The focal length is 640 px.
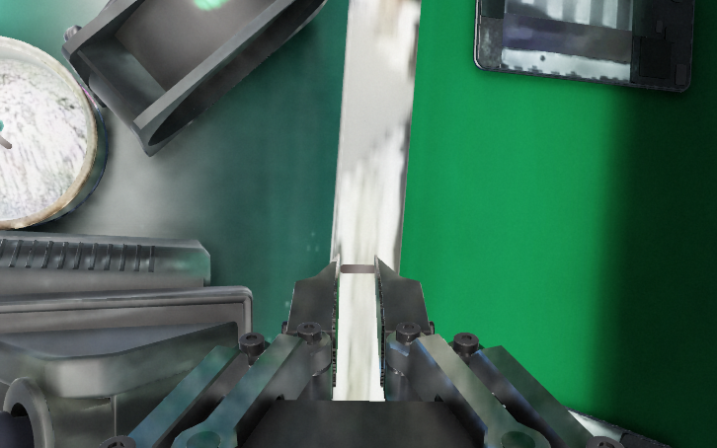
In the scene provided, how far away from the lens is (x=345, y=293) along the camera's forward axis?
0.374 m

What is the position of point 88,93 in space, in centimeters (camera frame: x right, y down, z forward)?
(-14.1, -6.9, 33.5)

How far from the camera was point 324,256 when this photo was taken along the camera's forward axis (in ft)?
1.225

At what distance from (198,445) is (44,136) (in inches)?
9.39

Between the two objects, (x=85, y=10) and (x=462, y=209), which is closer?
(x=85, y=10)

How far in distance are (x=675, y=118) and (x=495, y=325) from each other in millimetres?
193

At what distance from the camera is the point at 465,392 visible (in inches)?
4.69

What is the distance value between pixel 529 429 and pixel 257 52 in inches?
11.30

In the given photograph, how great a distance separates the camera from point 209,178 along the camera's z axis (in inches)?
13.92

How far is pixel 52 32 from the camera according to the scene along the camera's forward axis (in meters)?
0.329

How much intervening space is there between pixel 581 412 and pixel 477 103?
0.215 meters

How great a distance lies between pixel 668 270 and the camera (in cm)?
44.8

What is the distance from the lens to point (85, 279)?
0.252 meters

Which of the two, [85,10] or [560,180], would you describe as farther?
[560,180]

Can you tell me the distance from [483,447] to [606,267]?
0.358 m

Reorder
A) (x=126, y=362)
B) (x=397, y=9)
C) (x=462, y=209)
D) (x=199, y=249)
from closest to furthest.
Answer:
(x=126, y=362), (x=199, y=249), (x=397, y=9), (x=462, y=209)

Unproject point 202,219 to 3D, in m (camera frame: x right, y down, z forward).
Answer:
(-0.086, -0.002, 0.353)

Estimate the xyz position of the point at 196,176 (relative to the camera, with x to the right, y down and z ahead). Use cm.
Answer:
(-8.9, -2.6, 35.2)

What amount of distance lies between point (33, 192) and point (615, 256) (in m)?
0.356

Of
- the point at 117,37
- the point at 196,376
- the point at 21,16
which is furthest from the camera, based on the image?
the point at 21,16

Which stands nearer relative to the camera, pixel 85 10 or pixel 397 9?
pixel 85 10

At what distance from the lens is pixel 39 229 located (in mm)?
330

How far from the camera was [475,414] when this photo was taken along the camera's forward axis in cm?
11.4
